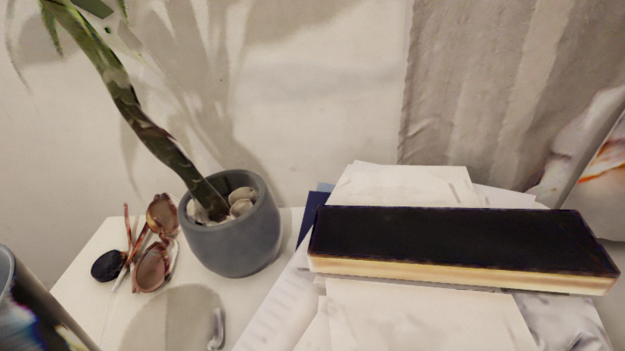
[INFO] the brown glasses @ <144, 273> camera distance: 25.2 cm
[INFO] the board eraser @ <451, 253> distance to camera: 16.0 cm
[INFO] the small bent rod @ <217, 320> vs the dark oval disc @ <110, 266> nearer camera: The small bent rod
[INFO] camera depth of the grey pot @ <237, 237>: 21.9 cm
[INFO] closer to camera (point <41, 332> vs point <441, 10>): Point <41, 332>
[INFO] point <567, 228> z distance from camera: 16.5 cm
